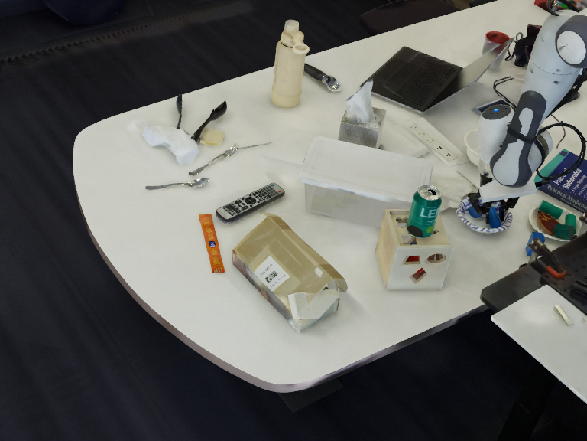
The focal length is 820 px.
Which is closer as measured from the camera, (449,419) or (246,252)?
(246,252)

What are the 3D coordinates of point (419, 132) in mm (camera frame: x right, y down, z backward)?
(383, -267, -2497)

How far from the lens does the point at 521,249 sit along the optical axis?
2144 mm

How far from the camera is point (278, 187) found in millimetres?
2194

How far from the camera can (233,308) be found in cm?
188.3

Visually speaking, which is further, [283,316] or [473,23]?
[473,23]

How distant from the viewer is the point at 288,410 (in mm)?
2591

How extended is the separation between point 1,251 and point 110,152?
0.953 metres

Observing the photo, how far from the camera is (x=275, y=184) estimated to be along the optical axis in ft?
7.225

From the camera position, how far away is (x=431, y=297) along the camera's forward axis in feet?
6.486

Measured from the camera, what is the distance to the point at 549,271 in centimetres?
185.0

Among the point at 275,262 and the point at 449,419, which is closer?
the point at 275,262

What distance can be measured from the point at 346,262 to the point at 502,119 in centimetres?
50.9

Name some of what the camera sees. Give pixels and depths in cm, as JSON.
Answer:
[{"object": "laptop", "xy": [418, 80], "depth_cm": 269.9}, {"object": "white plate", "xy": [536, 227], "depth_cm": 219.8}, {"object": "brown cardboard box", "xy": [276, 274], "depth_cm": 188.5}, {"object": "silver tissue box", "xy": [353, 123], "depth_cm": 226.7}, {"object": "flat white square panel", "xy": [527, 325], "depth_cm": 172.5}]

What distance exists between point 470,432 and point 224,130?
1.225 meters

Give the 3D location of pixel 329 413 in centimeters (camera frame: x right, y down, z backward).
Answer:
(11.3, 61.1, -260.0)

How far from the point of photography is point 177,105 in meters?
2.420

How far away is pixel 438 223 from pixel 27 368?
1427 mm
